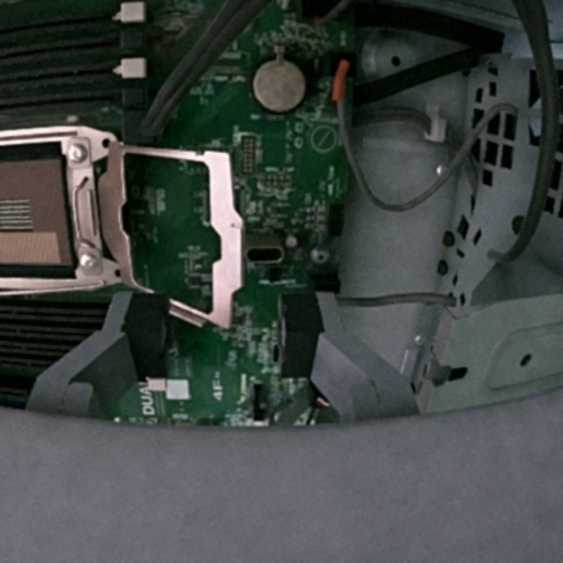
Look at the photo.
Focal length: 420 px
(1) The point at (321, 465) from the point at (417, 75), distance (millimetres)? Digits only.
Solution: 159
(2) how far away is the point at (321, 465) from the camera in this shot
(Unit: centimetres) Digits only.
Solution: 6.3
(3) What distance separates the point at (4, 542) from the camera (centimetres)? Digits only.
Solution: 4.5
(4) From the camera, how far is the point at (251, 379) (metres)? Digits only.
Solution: 0.207
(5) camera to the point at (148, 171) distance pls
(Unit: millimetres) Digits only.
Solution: 155
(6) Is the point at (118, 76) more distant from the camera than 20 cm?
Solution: nope
